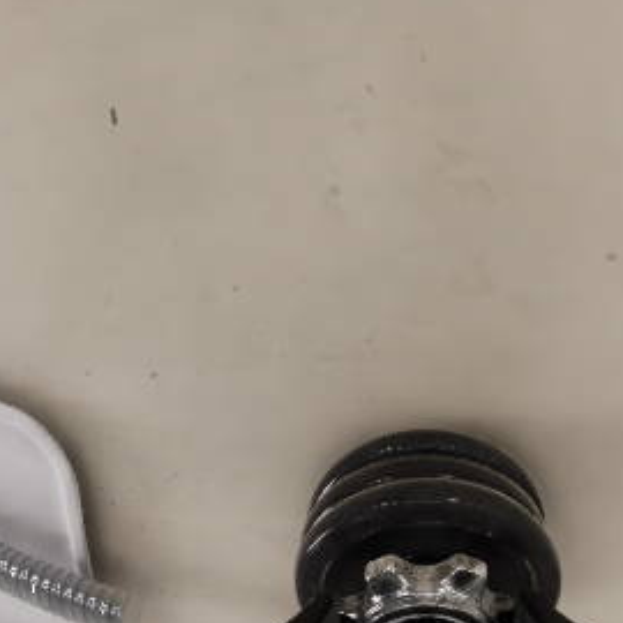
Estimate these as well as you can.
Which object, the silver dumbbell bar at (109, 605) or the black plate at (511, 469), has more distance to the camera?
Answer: The silver dumbbell bar
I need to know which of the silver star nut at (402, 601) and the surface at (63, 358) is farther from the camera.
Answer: The surface at (63, 358)
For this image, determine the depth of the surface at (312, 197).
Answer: Around 18.8 centimeters
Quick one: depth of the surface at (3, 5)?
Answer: Around 19.1 centimeters
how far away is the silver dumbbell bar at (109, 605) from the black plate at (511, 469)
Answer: Around 18.5 centimeters
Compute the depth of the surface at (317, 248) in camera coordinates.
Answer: Around 19.2 centimeters
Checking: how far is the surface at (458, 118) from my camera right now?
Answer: Around 17.1 centimeters
